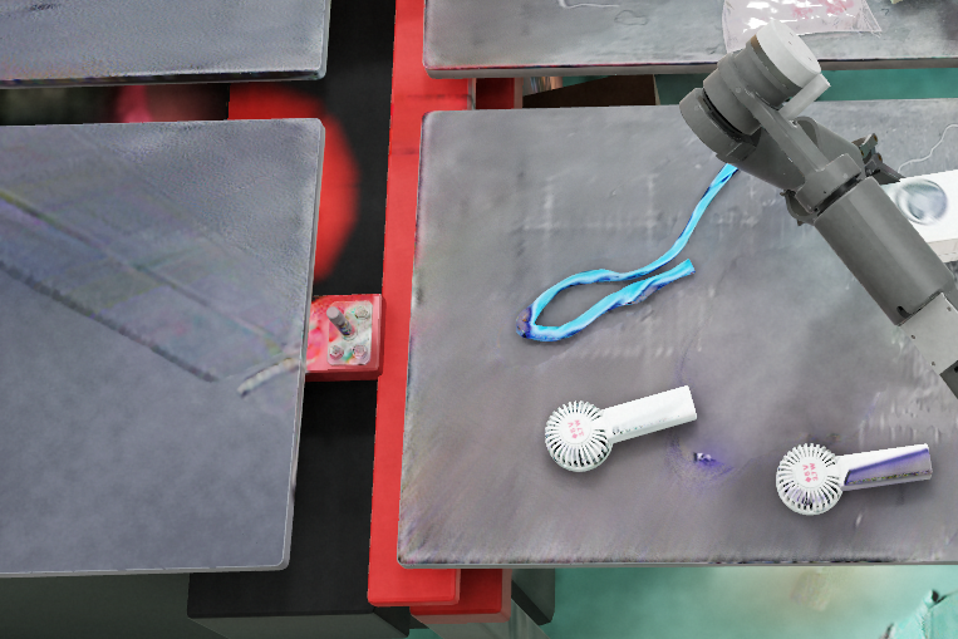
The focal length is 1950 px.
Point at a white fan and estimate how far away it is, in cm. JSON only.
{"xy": [623, 418], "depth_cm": 178.1}
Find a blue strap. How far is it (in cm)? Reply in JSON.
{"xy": [630, 291], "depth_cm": 184.6}
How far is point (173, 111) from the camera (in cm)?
210.9
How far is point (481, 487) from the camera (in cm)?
179.7
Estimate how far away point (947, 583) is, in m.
2.58
